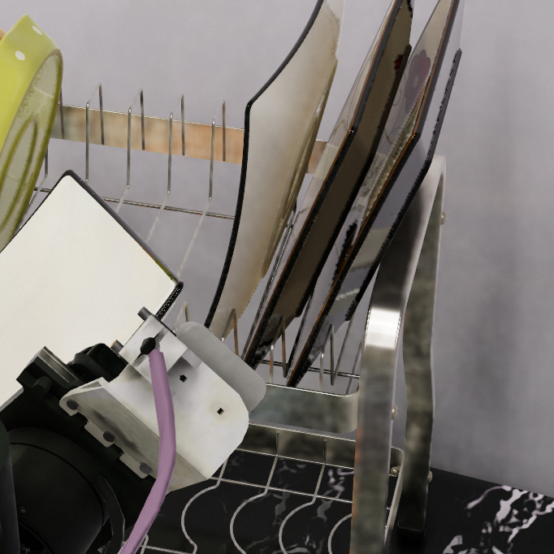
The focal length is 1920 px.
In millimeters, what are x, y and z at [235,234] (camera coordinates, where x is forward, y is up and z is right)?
(1057, 23, -23)

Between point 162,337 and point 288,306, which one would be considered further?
point 288,306

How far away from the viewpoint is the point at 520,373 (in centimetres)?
151.2

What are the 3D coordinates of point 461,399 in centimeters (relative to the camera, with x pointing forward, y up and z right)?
(154.8, -9.8, 14.8)

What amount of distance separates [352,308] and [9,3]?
1.551ft

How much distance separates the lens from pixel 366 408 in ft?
3.63

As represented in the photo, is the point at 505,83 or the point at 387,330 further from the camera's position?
the point at 505,83

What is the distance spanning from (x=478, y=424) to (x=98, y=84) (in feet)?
1.49

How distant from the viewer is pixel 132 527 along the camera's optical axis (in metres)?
1.53

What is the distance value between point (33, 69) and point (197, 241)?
1.336 ft

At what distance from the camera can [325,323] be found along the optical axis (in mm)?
1102

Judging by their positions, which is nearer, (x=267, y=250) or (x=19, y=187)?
(x=267, y=250)

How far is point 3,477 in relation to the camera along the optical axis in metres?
0.70

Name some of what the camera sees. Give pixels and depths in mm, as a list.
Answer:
- white plate (270, 164): 1048 mm
- metal dish rack (406, 253): 1124 mm
- square plate (339, 175): 1036 mm

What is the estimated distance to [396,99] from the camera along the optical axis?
1228 millimetres

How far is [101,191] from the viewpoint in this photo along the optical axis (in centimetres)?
154.6

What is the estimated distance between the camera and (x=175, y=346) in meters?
0.73

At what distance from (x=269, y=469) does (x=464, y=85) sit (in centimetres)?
38.8
